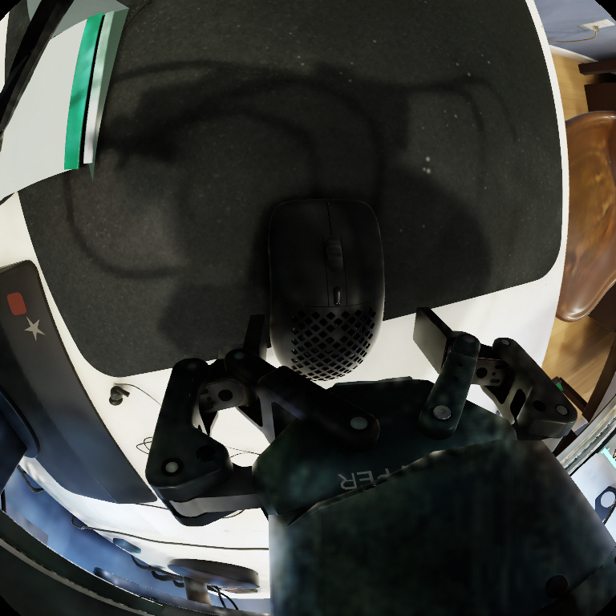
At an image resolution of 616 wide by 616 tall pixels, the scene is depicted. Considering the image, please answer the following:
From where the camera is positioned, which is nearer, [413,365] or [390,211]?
[390,211]

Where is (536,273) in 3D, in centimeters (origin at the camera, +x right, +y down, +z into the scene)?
(19.0, -2.9, 18.7)

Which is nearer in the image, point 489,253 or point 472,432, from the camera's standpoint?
point 472,432

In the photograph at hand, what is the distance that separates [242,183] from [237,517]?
376 mm

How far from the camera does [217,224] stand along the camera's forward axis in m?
0.152

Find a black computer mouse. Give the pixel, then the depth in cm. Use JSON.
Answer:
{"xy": [341, 311], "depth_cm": 14.2}

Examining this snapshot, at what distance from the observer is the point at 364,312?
14.6 cm

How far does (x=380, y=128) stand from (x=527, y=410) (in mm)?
152

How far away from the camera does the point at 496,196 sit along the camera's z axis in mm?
159

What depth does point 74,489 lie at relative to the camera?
0.243 m

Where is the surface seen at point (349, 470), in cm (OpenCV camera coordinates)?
(1.0, 4.1, 6.5)

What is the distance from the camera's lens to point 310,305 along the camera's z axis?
0.142 meters

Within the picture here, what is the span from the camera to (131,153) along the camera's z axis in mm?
127

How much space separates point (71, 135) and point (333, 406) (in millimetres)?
192

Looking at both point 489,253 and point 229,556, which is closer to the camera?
point 489,253

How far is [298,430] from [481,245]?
17.3 centimetres

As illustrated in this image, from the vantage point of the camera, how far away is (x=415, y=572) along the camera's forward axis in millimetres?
24

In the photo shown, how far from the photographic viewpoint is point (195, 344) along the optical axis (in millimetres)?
182
